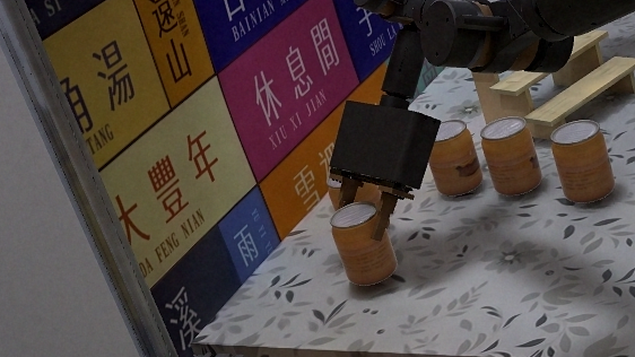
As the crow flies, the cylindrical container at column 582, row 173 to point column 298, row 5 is 0.50 m.
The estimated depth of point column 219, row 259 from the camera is 1.66 m.
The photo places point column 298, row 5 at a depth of 1.83 m.
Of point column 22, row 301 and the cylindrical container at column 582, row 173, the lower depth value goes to the cylindrical container at column 582, row 173.
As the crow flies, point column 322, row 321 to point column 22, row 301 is 0.98 m.
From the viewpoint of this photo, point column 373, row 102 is 1.98 m away.
